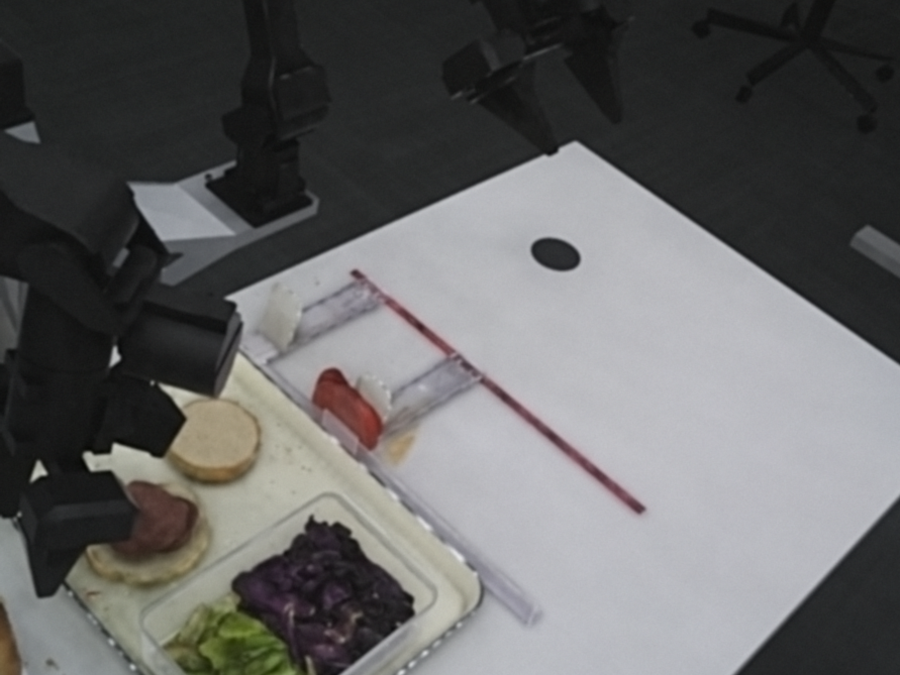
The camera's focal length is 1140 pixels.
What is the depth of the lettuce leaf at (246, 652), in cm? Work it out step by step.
Real size ≈ 4.5 cm
Edges: (219, 671), (274, 634)
Size in the image = sqrt((274 - 219)^2 + (671 - 634)^2) = 66 px
Depth = focal length * real size / size in the image = 1140 * 4.5 / 66 = 77.7 cm
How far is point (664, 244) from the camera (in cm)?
137.9
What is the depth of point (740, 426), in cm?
116.8
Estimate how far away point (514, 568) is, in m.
0.977
